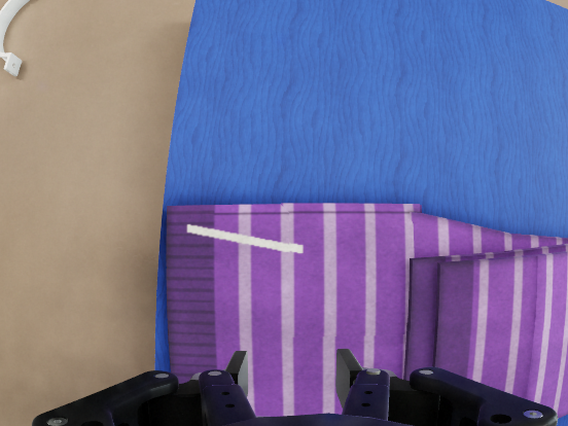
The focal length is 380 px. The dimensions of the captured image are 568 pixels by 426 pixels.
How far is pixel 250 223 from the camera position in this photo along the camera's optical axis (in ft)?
0.763

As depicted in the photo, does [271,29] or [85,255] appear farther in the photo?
[85,255]

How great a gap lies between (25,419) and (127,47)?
1.447 ft

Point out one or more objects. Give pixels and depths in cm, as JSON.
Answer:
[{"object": "white curved pipe clamp", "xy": [1, 23], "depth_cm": 35.7}]

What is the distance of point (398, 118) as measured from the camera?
24.9 cm

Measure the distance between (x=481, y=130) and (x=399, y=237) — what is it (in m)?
0.108

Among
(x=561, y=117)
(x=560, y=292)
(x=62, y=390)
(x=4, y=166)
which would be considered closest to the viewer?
(x=560, y=292)

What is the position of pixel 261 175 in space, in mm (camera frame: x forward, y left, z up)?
(245, 14, 25)

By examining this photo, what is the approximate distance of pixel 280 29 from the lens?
0.845 feet

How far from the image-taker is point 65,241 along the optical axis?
13.35 inches

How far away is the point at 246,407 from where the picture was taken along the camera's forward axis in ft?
0.280

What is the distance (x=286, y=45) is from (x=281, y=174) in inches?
3.84

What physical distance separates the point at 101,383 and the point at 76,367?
32mm

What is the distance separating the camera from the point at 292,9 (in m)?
0.260

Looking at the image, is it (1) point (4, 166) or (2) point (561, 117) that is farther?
(1) point (4, 166)

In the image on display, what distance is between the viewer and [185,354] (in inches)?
8.79

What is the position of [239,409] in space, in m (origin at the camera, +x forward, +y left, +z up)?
(0.085, 0.011, -0.049)

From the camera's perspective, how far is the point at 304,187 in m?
0.244
